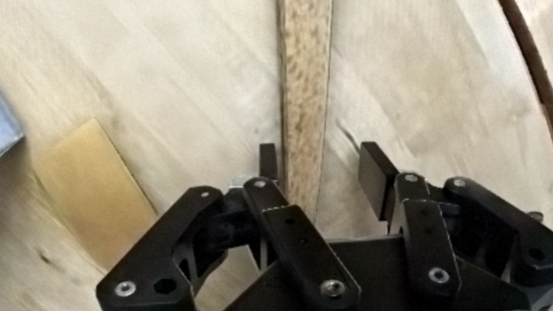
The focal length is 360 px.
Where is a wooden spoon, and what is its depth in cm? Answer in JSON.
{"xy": [301, 15], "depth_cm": 14.9}
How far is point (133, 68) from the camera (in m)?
0.166
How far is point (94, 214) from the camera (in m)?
0.193
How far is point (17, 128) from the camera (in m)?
0.173
